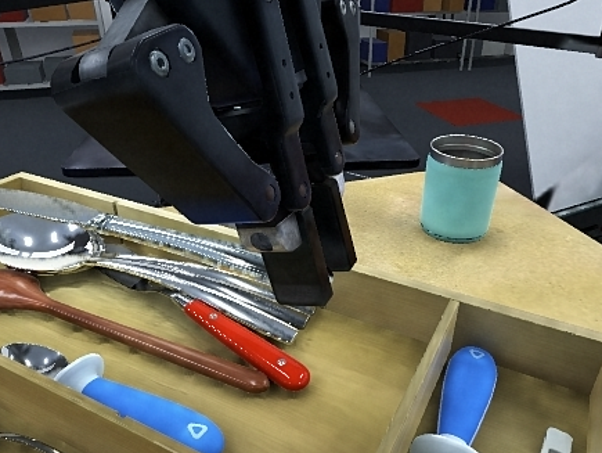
Out of the surface at x=78, y=423 and the teal mug @ x=453, y=212, which is closer in?
It's the surface at x=78, y=423.
What's the distance from my viewpoint to the red handled utensil @ x=266, y=362? Use centimetres.
Depth: 26.2 cm.
depth of the brown wooden spoon @ x=4, y=281
Use centimetres.
33.0 cm from the camera.
Estimate the camera's range to the metal knife @ x=40, y=205. Use centimetres.
Its depth is about 25.7 cm.
Find the depth of the surface at x=54, y=360. Use centimetres.
Around 26.8 cm.
